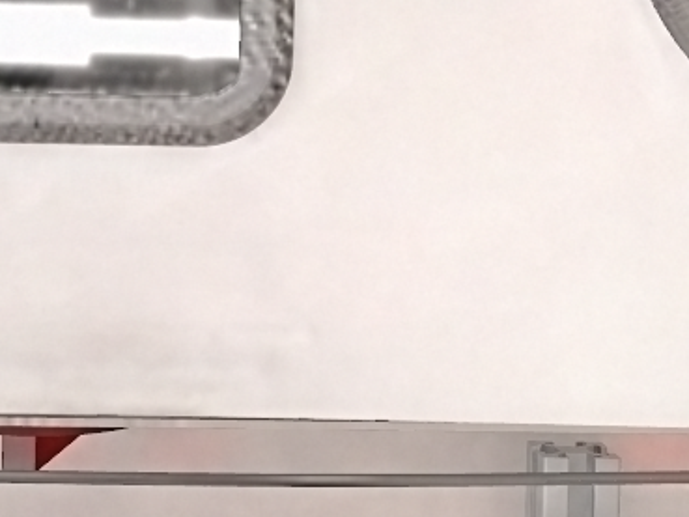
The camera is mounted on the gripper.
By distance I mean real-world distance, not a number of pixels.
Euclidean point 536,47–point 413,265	4 centimeters.
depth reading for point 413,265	21 centimeters.
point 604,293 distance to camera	22 centimeters.
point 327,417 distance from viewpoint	21 centimeters.
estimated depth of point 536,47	21 centimeters.
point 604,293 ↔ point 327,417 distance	5 centimeters.
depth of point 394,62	21 centimeters.
